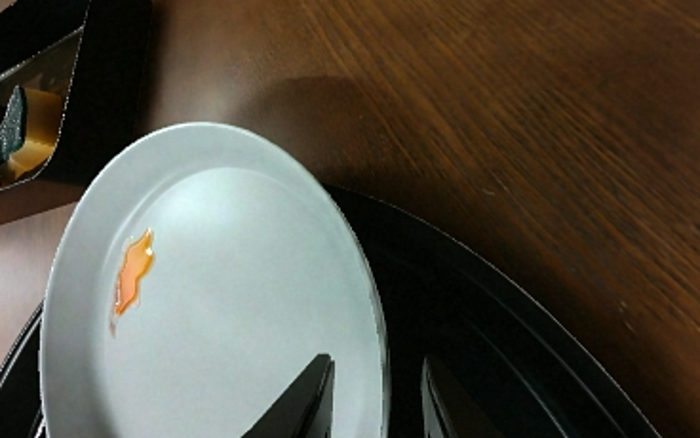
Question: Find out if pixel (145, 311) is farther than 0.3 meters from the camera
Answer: No

